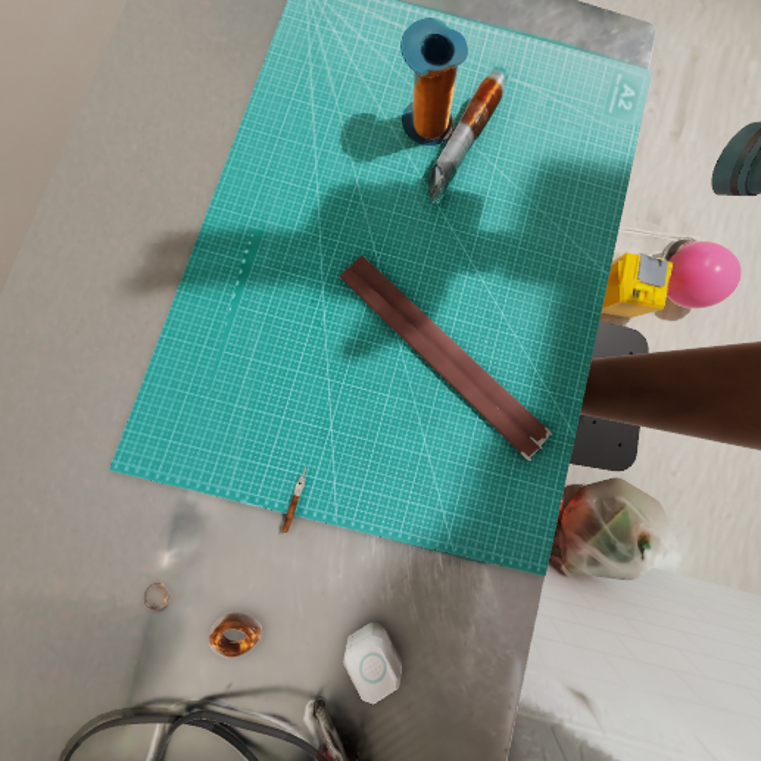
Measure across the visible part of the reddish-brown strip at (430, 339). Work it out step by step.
Real size ≈ 28.1 cm
Opposite edges: (352, 263), (542, 448)
Apparent size = √((542 - 352)² + (448 - 263)²) = 265 px
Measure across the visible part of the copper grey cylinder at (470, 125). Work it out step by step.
Real size ≈ 17.2 cm
Opposite edges: (429, 198), (504, 67)
Apparent size = √((504 - 429)² + (198 - 67)²) = 151 px
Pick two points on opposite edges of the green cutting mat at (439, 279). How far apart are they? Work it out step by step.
Real size ≈ 45.0 cm
Opposite edges: (203, 222), (600, 318)
Apparent size = √((600 - 203)² + (318 - 222)²) = 408 px
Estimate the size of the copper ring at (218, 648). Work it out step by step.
Real size ≈ 4.7 cm
Opposite edges: (209, 635), (262, 635)
Apparent size = 262 - 209 = 53 px
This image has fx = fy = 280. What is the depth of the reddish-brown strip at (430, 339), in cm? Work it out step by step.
Depth = focal length × real size / apparent size = 280 × 28.1 / 265 = 29.7 cm
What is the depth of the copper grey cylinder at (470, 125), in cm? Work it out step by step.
Depth = focal length × real size / apparent size = 280 × 17.2 / 151 = 31.9 cm
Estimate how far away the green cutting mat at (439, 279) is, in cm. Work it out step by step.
Depth = focal length × real size / apparent size = 280 × 45.0 / 408 = 30.9 cm
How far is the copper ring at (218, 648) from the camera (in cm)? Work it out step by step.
Depth = focal length × real size / apparent size = 280 × 4.7 / 53 = 24.8 cm
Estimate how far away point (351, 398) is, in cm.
29.0
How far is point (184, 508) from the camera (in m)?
0.275
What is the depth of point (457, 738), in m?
0.269
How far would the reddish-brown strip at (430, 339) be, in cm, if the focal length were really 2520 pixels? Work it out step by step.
Depth = focal length × real size / apparent size = 2520 × 28.1 / 265 = 267.2 cm
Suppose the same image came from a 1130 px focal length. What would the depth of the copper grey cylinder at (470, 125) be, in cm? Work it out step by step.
Depth = focal length × real size / apparent size = 1130 × 17.2 / 151 = 128.7 cm
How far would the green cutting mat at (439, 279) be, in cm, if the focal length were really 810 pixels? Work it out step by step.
Depth = focal length × real size / apparent size = 810 × 45.0 / 408 = 89.3 cm
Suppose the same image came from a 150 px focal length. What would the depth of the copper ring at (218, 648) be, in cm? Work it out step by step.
Depth = focal length × real size / apparent size = 150 × 4.7 / 53 = 13.3 cm
